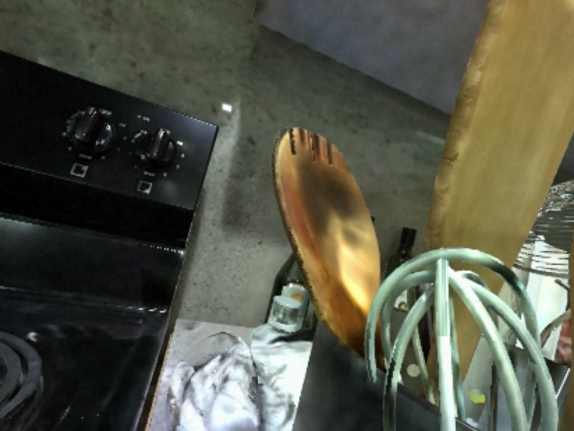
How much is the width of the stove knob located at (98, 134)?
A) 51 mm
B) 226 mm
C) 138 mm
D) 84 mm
A)
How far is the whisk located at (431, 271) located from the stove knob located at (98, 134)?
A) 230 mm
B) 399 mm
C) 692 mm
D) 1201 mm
B)
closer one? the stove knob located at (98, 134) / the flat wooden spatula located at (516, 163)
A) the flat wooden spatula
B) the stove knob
A)
